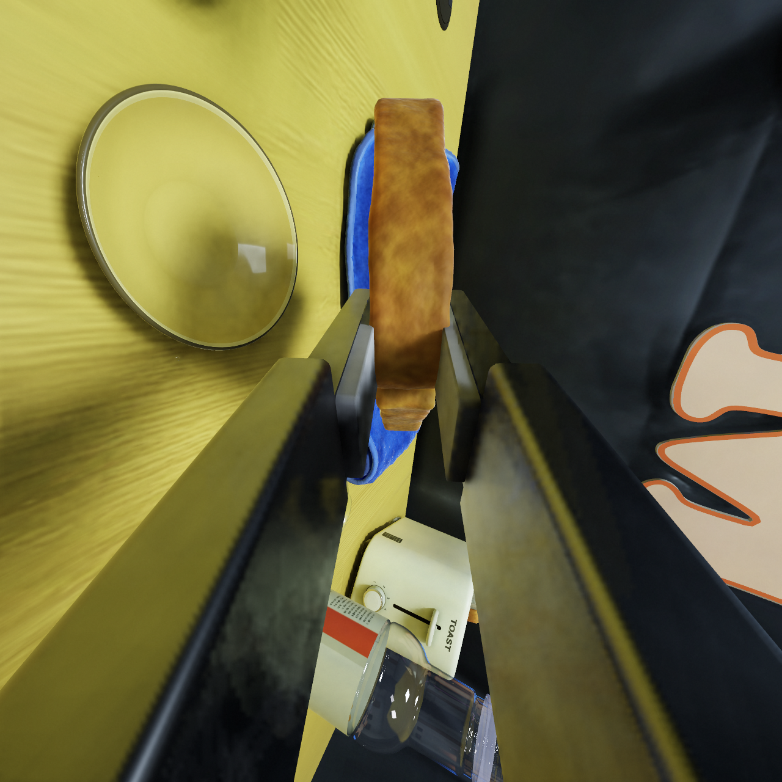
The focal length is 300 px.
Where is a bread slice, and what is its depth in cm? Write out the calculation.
Location: (424, 200)
Edges: (368, 264), (453, 264)
Apparent size = 453 - 368 = 85 px
Physical size ~ 1.7 cm
Distance from the camera = focal length * physical size / apparent size = 300 * 1.7 / 85 = 6.0 cm
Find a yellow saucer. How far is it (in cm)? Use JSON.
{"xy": [179, 152], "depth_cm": 11.8}
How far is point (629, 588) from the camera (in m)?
0.017
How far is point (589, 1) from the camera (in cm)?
37.7
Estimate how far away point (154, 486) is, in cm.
14.7
